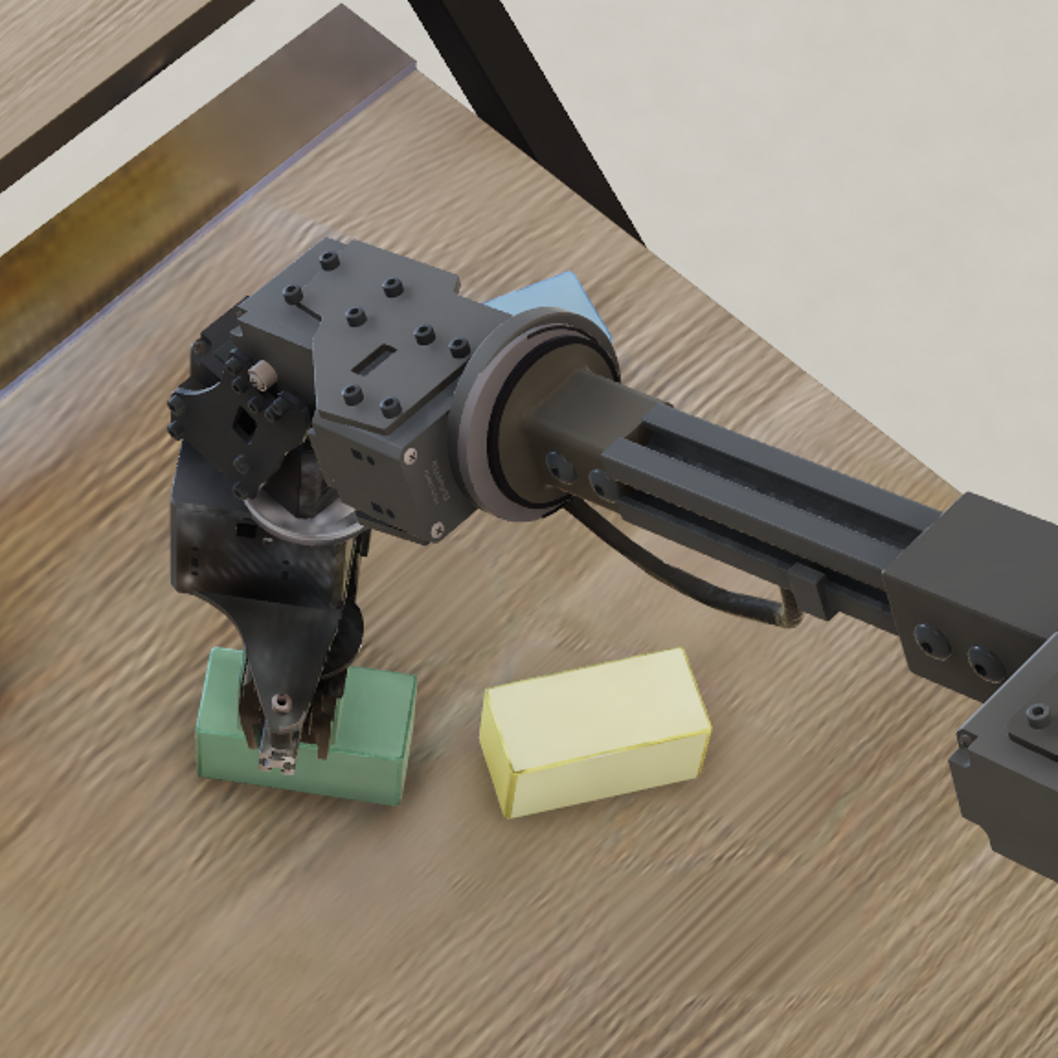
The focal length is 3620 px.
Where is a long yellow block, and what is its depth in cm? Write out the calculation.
Location: (610, 720)
Edges: (485, 756), (704, 708)
Size in pixels = sqrt((704 - 485)^2 + (756 - 708)^2) = 224 px
True size ≈ 6.5 cm
Depth = focal length * true size / size in pixels = 3620 * 6.5 / 224 = 105.0 cm
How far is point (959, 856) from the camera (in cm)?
105.0
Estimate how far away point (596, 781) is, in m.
1.045
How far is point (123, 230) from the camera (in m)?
1.153
